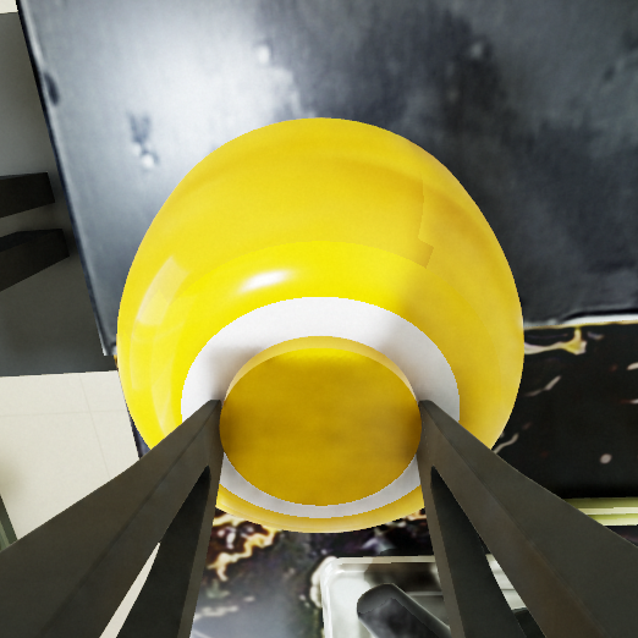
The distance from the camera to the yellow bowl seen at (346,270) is 9cm.
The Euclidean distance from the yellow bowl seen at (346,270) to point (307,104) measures 9cm.
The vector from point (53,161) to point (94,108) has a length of 64cm.
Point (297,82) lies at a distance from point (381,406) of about 11cm.
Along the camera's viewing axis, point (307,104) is 14cm out.
